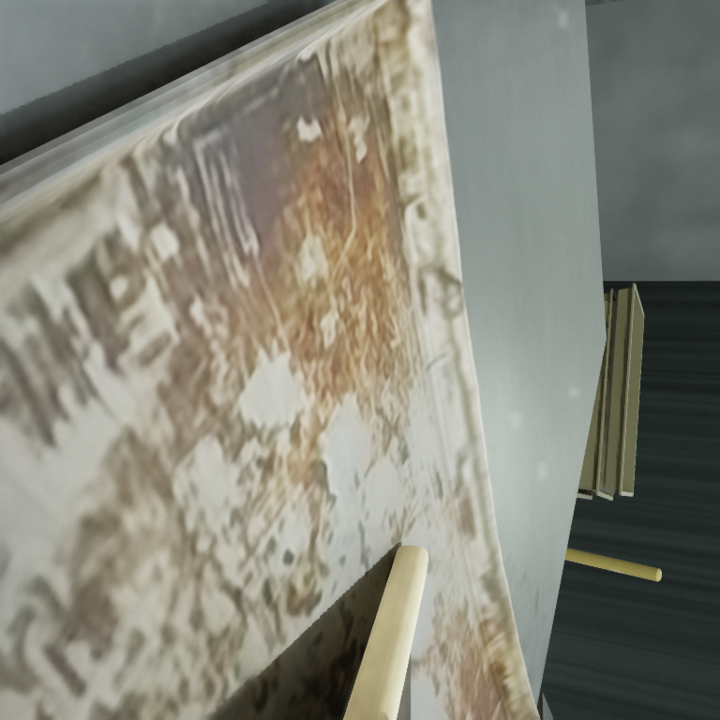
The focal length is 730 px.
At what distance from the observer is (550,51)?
541 millimetres

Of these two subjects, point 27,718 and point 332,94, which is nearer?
point 27,718

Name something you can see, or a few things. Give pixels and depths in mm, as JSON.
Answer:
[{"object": "bench scraper", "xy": [391, 689], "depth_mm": 204}]

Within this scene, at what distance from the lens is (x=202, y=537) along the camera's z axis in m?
0.178

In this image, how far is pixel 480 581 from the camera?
0.400 m

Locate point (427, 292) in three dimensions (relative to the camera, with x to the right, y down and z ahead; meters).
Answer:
(0.028, -0.028, 0.303)

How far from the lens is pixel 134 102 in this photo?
124mm

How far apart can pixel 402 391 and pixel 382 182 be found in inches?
3.32

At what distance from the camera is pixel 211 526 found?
7.14 inches

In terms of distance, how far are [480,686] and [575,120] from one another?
47.6 centimetres

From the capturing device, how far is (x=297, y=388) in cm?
21.6

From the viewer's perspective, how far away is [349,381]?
0.817 ft

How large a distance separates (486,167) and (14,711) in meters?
0.346

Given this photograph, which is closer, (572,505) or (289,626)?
(289,626)

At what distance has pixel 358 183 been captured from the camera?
0.801 ft

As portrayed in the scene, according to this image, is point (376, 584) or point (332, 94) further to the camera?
point (376, 584)

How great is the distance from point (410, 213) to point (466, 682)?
26.3 centimetres

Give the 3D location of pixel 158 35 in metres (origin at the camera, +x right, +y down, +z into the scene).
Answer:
(-0.045, -0.073, 0.164)
